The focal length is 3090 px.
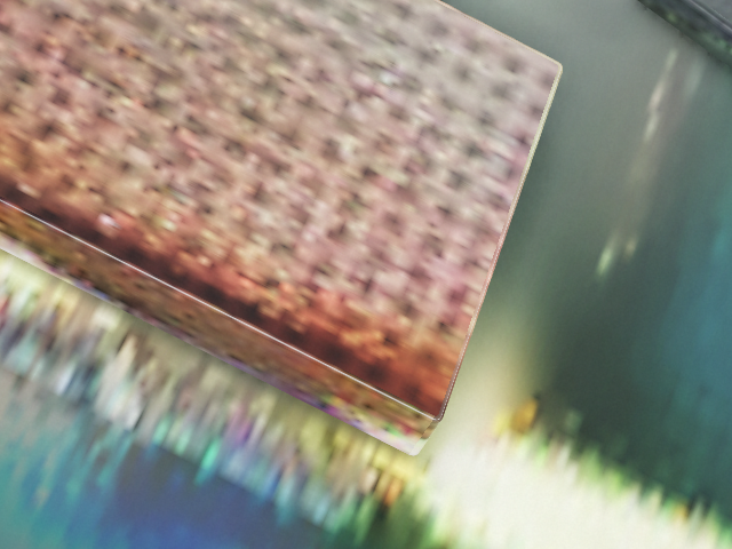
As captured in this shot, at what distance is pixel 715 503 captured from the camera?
1.760 ft

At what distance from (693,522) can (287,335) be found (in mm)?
80

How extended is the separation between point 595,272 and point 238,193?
0.07 m

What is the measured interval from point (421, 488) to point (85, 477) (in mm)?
58

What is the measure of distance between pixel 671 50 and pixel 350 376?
0.379 ft

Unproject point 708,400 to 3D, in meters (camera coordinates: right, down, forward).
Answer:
(0.061, 0.022, 0.548)

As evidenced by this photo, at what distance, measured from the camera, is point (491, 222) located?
0.54 m

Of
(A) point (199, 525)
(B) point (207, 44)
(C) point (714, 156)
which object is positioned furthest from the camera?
(C) point (714, 156)

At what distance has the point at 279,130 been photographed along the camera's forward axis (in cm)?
53.2

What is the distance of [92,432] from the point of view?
504 millimetres

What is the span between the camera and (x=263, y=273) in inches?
20.30

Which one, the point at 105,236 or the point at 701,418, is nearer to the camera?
the point at 105,236

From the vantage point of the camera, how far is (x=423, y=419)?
1.679ft

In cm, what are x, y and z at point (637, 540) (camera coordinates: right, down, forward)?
(4.6, 4.5, 52.7)

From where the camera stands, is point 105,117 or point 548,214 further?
point 548,214

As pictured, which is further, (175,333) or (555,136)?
(555,136)

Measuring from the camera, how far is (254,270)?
20.29 inches

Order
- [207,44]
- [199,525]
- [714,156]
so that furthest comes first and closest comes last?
[714,156] > [207,44] > [199,525]

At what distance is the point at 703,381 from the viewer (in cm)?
55.0

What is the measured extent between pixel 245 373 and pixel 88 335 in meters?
0.03

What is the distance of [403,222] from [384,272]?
0.038 ft

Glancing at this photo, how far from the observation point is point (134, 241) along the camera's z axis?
51.1cm

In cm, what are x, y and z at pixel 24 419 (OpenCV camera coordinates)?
(-5.5, 2.4, 50.2)
